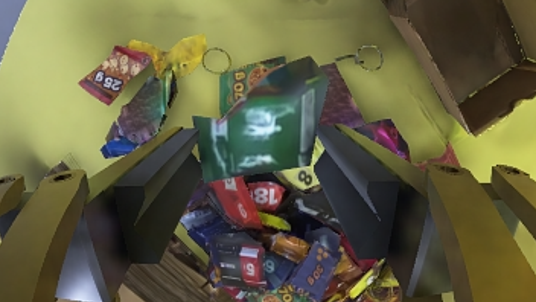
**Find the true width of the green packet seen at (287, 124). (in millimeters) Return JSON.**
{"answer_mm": 51}

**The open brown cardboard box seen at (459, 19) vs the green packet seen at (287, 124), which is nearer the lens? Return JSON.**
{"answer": "green packet"}

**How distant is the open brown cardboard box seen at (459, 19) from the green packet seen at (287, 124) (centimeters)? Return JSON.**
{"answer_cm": 22}

